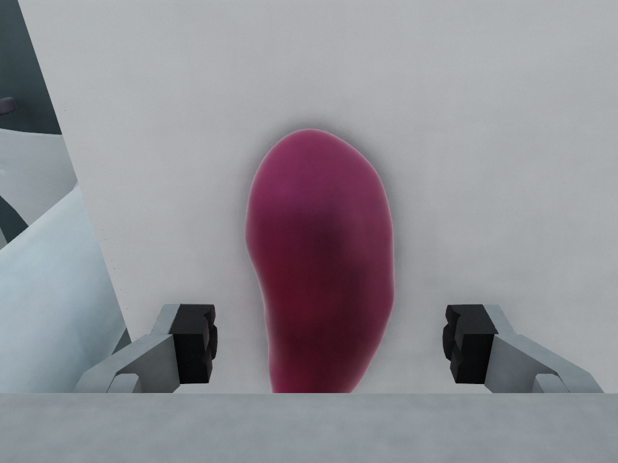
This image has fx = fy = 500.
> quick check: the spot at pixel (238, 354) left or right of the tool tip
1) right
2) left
2
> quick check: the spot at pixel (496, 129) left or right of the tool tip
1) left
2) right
2
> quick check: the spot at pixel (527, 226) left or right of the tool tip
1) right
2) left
1
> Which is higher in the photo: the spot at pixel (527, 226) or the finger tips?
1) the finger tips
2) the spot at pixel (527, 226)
2
